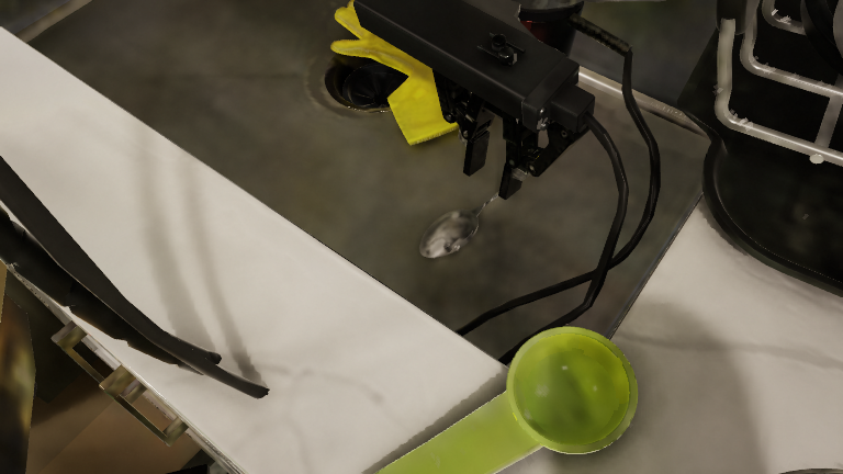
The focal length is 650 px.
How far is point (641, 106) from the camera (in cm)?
62.5
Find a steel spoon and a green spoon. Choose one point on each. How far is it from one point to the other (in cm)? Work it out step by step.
Steel spoon: pixel (461, 222), depth ≈ 54.8 cm
Green spoon: pixel (551, 373), depth ≈ 22.5 cm
Offset in the image plane ≈ 6.1 cm
Depth offset = 54.8 - 22.5 = 32.3 cm
Total distance = √(offset in the image plane² + depth offset²) = √(6.1² + 32.3²) = 32.9 cm
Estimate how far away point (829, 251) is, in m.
0.249
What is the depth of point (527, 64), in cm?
34.8
